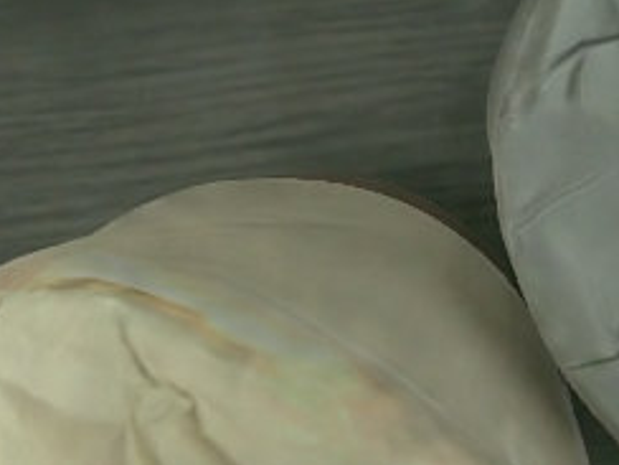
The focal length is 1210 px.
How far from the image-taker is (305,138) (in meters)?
0.26

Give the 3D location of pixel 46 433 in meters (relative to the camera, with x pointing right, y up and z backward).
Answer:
(-0.026, -0.020, -0.121)

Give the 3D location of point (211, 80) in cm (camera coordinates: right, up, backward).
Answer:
(-2.0, 3.2, -26.3)

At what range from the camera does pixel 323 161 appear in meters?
0.26

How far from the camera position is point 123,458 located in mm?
119

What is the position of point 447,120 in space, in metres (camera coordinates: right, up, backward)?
(0.030, 0.024, -0.258)

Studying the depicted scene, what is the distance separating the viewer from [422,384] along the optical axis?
0.13 meters

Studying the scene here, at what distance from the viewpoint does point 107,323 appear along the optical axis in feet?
0.39

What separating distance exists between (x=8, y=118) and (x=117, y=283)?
6.18 inches

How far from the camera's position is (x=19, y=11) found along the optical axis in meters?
0.27

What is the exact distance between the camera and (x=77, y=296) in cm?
12.1

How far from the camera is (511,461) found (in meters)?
0.13

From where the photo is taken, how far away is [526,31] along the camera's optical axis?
14.3cm
